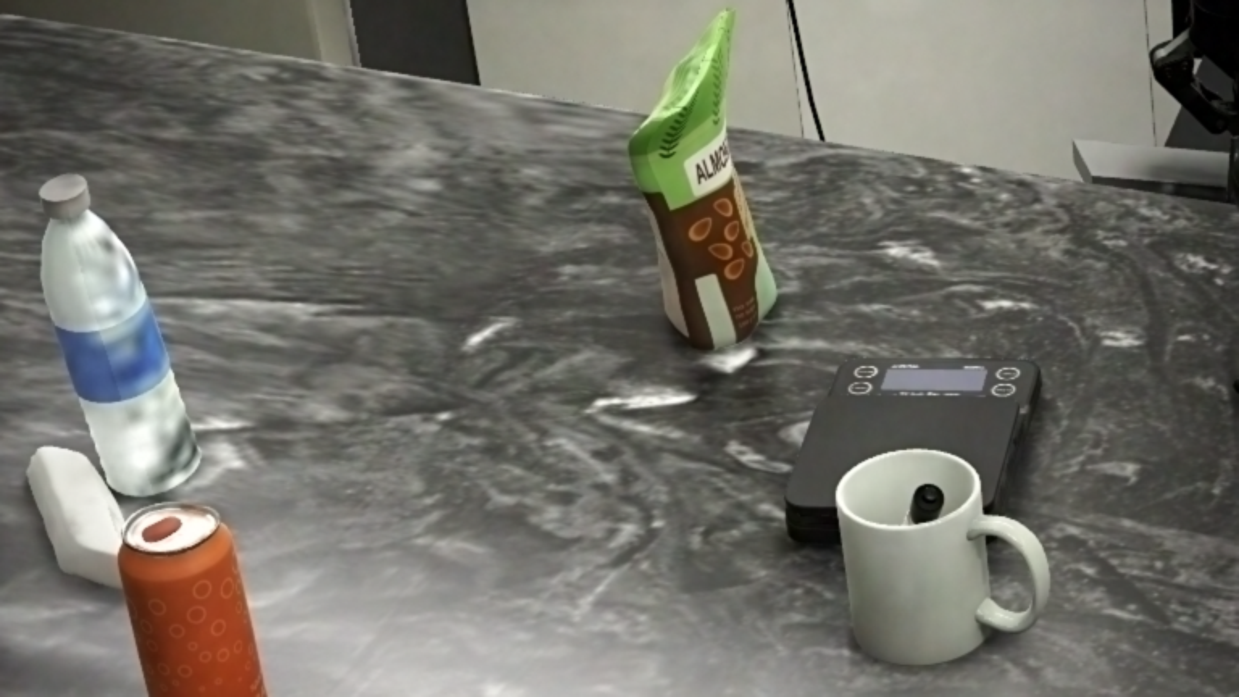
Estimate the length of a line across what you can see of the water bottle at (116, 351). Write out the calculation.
True span ~ 6.1 cm
Endpoints: (67, 368), (161, 337)
Span in pixels = sqrt((161 - 67)**2 + (368 - 337)**2) = 99 px
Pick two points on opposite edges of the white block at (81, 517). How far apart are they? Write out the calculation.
True span ~ 4.8 cm
Endpoints: (46, 531), (117, 505)
Span in pixels = sqrt((117 - 46)**2 + (531 - 505)**2) = 76 px
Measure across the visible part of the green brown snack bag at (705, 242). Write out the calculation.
True span ~ 19.3 cm
Endpoints: (679, 63), (721, 348)
Span in pixels = sqrt((721 - 679)**2 + (348 - 63)**2) = 288 px
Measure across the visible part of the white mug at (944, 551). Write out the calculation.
True span ~ 11.9 cm
Endpoints: (930, 450), (959, 658)
Span in pixels = sqrt((959 - 930)**2 + (658 - 450)**2) = 210 px
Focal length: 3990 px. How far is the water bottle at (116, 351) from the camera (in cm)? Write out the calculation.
Depth = focal length * true span / span in pixels = 3990 * 6.1 / 99 = 245.8 cm
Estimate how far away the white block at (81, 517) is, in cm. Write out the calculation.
Depth = focal length * true span / span in pixels = 3990 * 4.8 / 76 = 252.0 cm
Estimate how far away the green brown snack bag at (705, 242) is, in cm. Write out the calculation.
Depth = focal length * true span / span in pixels = 3990 * 19.3 / 288 = 267.4 cm
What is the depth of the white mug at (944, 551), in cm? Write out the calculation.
Depth = focal length * true span / span in pixels = 3990 * 11.9 / 210 = 226.1 cm
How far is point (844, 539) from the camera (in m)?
2.244
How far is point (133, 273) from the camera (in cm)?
247.7
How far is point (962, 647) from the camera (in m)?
2.256
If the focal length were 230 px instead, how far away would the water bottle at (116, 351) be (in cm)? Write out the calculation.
Depth = focal length * true span / span in pixels = 230 * 6.1 / 99 = 14.2 cm
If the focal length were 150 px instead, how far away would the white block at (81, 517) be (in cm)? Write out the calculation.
Depth = focal length * true span / span in pixels = 150 * 4.8 / 76 = 9.5 cm
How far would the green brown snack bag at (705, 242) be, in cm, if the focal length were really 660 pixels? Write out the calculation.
Depth = focal length * true span / span in pixels = 660 * 19.3 / 288 = 44.2 cm
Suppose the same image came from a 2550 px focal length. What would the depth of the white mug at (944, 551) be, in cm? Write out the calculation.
Depth = focal length * true span / span in pixels = 2550 * 11.9 / 210 = 144.5 cm
